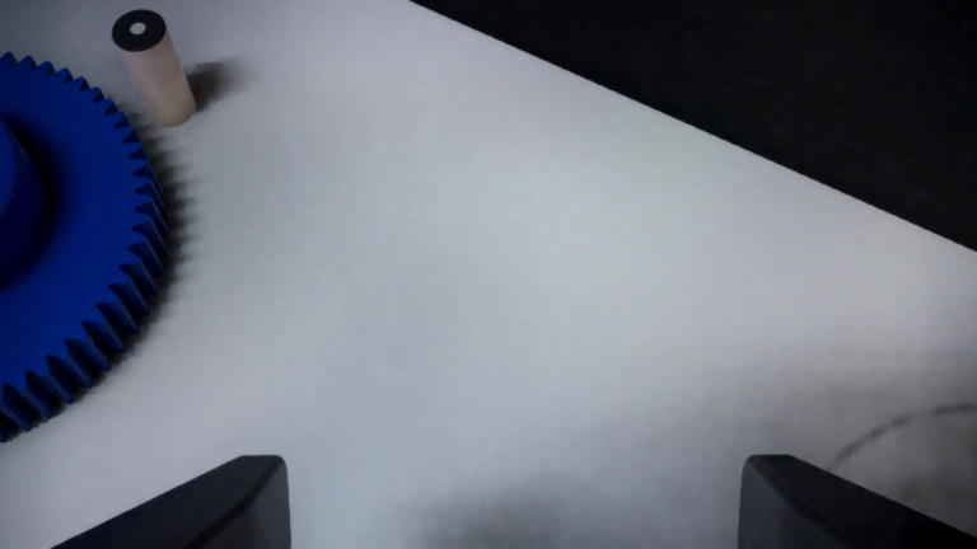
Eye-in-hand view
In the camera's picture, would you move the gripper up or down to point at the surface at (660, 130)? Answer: up
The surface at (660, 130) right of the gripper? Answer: yes
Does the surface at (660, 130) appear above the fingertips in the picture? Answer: yes
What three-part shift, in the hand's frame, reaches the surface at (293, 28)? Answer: left: 35 mm, up: 40 mm and forward: 92 mm
